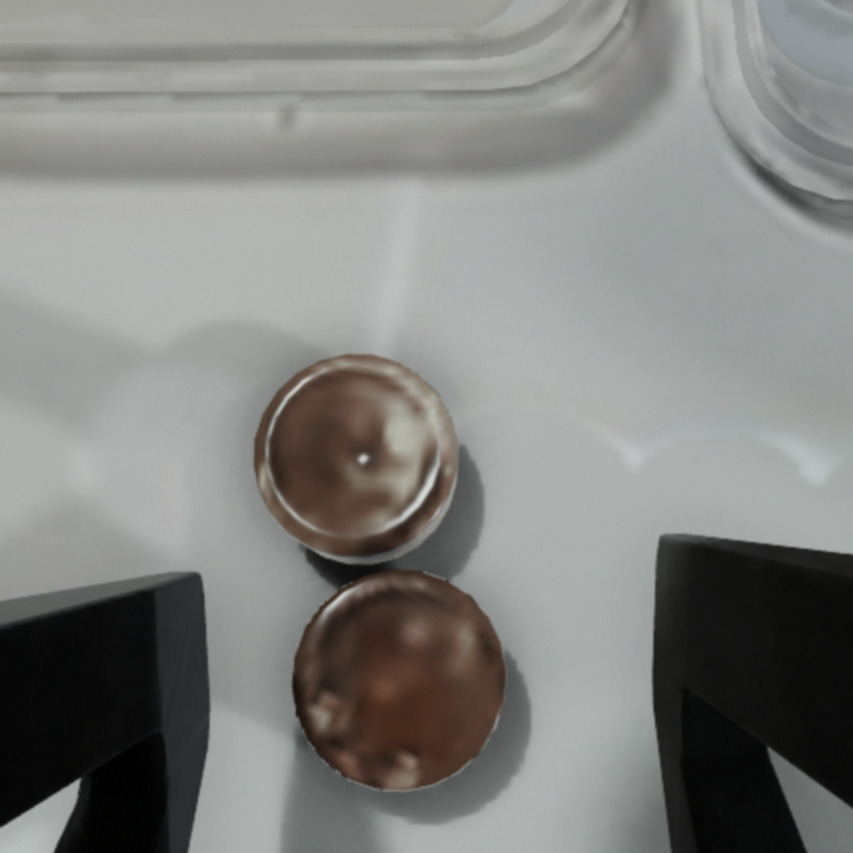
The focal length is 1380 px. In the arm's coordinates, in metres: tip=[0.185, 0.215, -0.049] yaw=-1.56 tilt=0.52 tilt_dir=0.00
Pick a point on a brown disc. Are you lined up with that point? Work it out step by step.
Brown disc: pixel (371, 709)
Spot straight below the gripper: (436, 640)
Offset right in the image ≈ -0.006 m
Offset up in the image ≈ -0.006 m
Image right, in the arm's axes = (cos(yaw), sin(yaw)) = (cos(-1.56), sin(-1.56)) = (0.011, -1.000)
Image up, in the arm's axes = (-sin(yaw), cos(yaw)) = (1.000, 0.011)
Move = offset right * image right + offset up * image up = -0.006 * (0.011, -1.000) + (-0.006) * (1.000, 0.011) = (-0.006, 0.006) m
Goal = tip + move = (0.185, 0.215) + (-0.006, 0.006) = (0.179, 0.221) m
Length of the move = sqrt((-0.006)^2 + 0.006^2) = 0.008 m
Lined up (within 0.02 m)? 0.008 < 0.02, so yes
